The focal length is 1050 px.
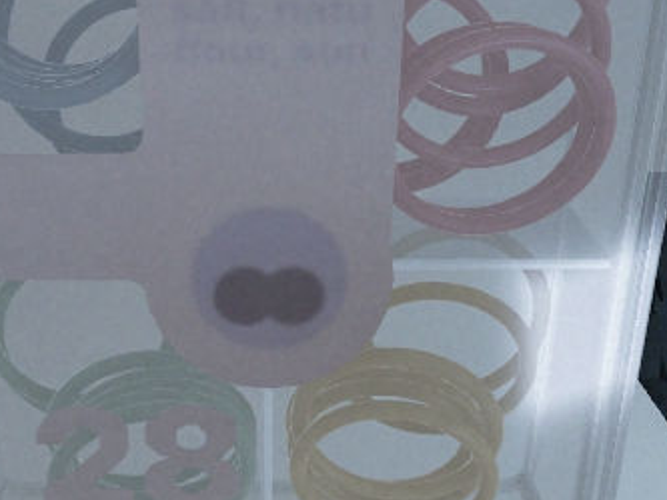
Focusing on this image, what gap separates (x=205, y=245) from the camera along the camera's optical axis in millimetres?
86

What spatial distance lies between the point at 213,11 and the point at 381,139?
16mm

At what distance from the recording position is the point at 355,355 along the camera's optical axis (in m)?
0.091

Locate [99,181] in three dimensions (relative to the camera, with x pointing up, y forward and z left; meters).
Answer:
(0.006, 0.083, 0.019)

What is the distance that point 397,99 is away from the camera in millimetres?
83

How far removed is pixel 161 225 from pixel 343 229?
0.049ft

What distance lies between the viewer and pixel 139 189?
84 millimetres

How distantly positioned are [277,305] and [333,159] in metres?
0.014

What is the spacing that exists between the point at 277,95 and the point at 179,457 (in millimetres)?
34

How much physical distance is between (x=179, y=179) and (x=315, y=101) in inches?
0.49

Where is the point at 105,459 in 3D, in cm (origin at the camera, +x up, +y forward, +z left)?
(-1.9, 9.3, 2.1)

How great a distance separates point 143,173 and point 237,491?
0.032 m

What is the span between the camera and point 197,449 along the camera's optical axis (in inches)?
3.68

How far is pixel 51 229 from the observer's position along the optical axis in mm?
84

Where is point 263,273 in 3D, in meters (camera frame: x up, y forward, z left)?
(-0.002, 0.087, 0.006)

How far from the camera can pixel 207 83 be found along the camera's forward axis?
0.265 feet

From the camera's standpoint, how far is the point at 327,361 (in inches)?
3.58

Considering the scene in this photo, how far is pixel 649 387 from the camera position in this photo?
0.094 meters
